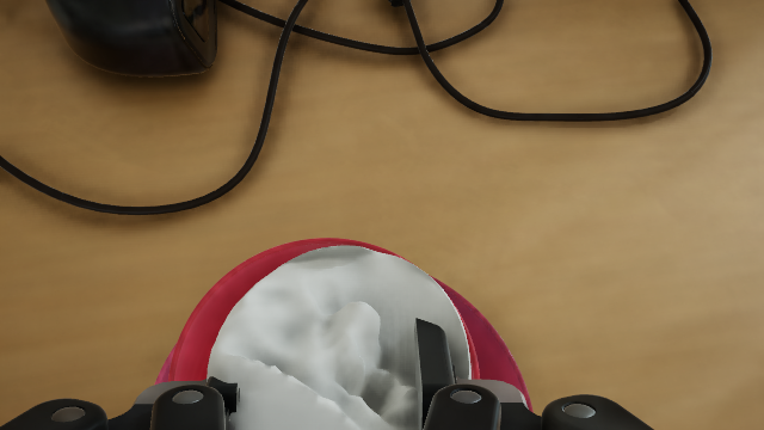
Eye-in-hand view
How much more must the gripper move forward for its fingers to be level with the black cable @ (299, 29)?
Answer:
20.0 centimetres
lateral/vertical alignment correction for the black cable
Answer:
2.6 centimetres left, 6.0 centimetres up
